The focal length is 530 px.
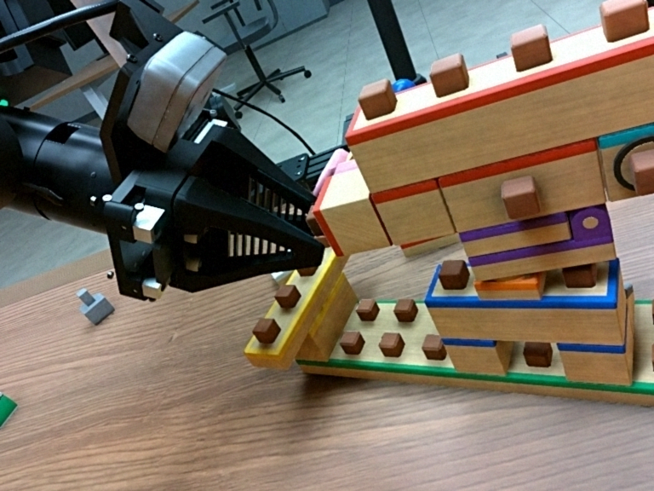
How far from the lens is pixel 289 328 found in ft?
1.161

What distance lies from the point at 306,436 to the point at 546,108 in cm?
26.1

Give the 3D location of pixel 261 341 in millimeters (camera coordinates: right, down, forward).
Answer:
(-44, 64, 353)

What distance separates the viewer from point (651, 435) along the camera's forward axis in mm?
268

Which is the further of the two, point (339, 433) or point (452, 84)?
point (339, 433)

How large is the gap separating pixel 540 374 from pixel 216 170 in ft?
0.713

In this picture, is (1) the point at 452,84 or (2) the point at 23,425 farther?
(2) the point at 23,425

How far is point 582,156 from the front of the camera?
21.0 centimetres

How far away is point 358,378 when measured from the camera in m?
0.382

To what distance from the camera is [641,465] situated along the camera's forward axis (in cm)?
25.9

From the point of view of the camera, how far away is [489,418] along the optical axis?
313mm

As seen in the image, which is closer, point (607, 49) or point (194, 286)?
point (607, 49)

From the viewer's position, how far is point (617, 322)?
24.9 centimetres

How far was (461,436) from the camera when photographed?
31.3 cm

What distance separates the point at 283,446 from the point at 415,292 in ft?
0.511

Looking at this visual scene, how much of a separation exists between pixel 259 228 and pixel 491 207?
0.365 ft

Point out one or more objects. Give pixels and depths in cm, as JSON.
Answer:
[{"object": "wooden block", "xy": [335, 212], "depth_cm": 25.7}, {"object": "hinge", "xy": [519, 251], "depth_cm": 24.7}, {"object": "long red-edged brick", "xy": [616, 53], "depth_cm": 18.4}, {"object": "blue-rimmed block", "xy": [596, 314], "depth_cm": 25.1}]

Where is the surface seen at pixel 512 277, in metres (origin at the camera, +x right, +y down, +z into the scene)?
(0.091, 0.016, 0.259)
